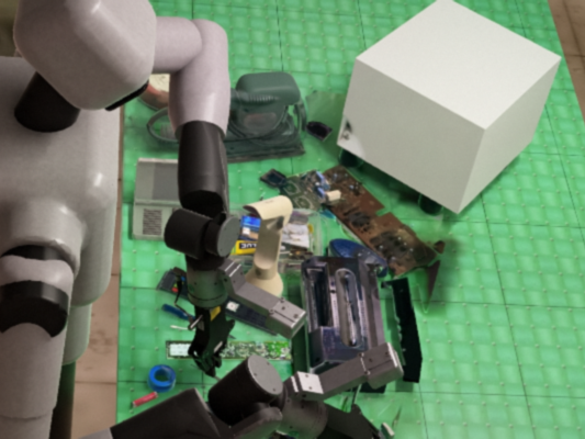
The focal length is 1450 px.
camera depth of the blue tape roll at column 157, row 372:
217 cm
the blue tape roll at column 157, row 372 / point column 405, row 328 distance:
40 cm
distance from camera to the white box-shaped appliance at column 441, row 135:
237 cm
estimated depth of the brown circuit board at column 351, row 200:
250 cm
